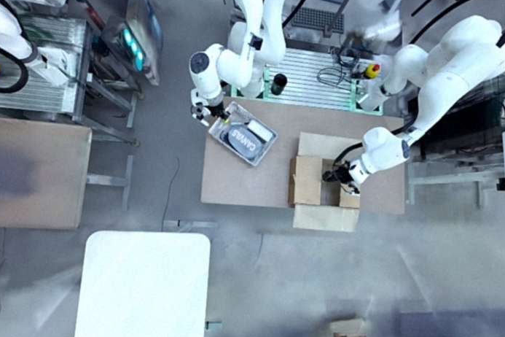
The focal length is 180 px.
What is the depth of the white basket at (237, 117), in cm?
100.3
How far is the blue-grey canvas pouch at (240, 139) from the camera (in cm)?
91.8
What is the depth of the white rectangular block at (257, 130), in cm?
93.5
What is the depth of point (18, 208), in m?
0.950
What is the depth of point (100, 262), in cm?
84.6
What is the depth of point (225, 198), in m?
0.928
